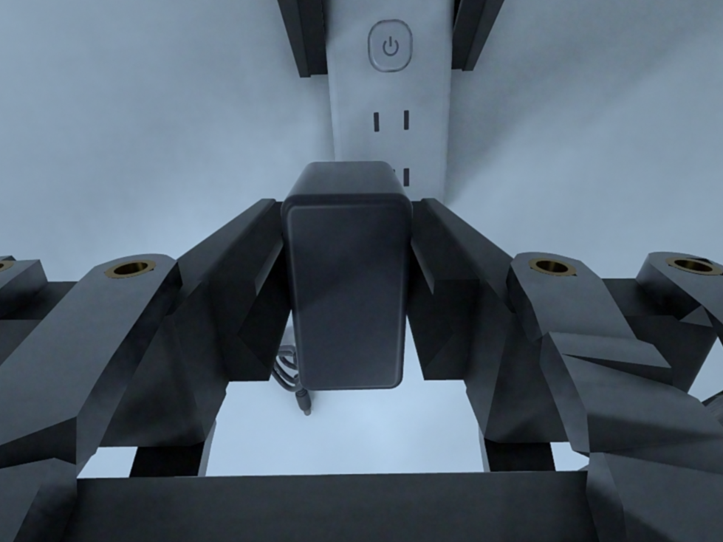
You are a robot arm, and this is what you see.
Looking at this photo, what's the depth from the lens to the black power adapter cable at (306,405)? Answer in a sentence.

The black power adapter cable at (306,405) sits about 24.2 centimeters away.

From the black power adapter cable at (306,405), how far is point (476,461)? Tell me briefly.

Around 16.0 centimeters, point to point.

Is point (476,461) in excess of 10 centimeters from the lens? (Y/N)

Y.

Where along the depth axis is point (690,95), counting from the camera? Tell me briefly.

Depth: 17.4 centimeters.

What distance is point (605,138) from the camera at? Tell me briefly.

Maybe 18.2 centimeters.

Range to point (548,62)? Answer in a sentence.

Point (548,62) sits about 16.5 centimeters away.

